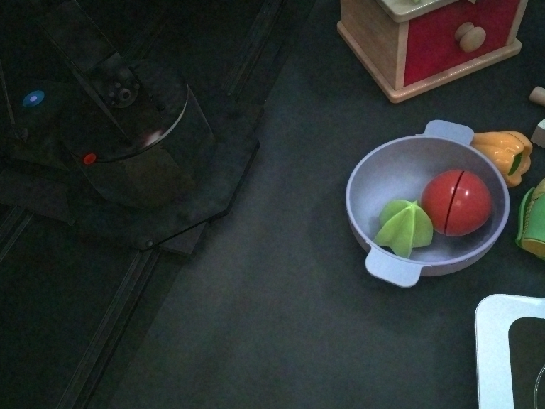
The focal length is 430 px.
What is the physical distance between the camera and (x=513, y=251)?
0.349 metres

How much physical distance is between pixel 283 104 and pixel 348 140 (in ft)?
0.305

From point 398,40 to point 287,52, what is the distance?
0.571 feet

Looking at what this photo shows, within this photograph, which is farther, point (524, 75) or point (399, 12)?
point (524, 75)

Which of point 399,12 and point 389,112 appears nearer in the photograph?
point 399,12

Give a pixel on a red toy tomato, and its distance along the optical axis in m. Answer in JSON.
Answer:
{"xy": [462, 218], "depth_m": 0.321}

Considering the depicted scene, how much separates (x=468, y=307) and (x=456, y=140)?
0.135 metres

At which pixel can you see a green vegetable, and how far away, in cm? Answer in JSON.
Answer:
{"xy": [404, 225], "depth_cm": 33.5}

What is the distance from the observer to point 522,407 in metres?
0.262

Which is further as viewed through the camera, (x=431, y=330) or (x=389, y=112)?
(x=389, y=112)

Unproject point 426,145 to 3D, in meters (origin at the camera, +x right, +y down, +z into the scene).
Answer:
(0.133, -0.051, 0.369)

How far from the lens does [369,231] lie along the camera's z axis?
37.1 cm

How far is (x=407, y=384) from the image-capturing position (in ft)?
1.027

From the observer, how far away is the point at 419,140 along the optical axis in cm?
36.6

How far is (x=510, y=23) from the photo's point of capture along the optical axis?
0.426m

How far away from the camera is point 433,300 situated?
34.1cm

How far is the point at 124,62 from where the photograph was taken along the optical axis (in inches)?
12.24

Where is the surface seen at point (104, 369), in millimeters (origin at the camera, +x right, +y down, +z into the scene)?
(-142, 140, 361)

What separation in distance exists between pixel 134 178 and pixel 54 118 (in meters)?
0.141
